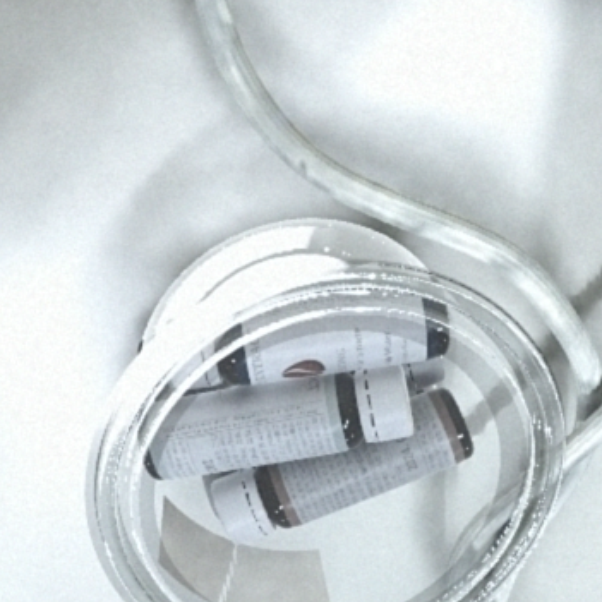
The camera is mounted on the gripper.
For this image, is the clear plastic container seen at (364, 244) less than 350 mm away from the camera? Return JSON. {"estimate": true}
please estimate depth for point (517, 313)
Measure in mm. Return JSON. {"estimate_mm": 316}
Say the depth of point (175, 95). Measure in mm. Return JSON. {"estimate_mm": 277}
Relative to point (271, 139), how far back does point (403, 184) sit (mm)? Return JSON. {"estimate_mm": 52}
Is point (38, 67) in excess of 200 mm from the lens? Return JSON. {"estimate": true}
What's the as-the-crow-flies distance from point (271, 139) to the clear plastic container seen at (364, 244) (mm)? Return JSON. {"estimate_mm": 44}
Depth of point (163, 76) from the viewer (mm)? Return JSON. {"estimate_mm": 274}
depth from camera for point (100, 285)
Measure in mm. Return JSON. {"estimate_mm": 294}
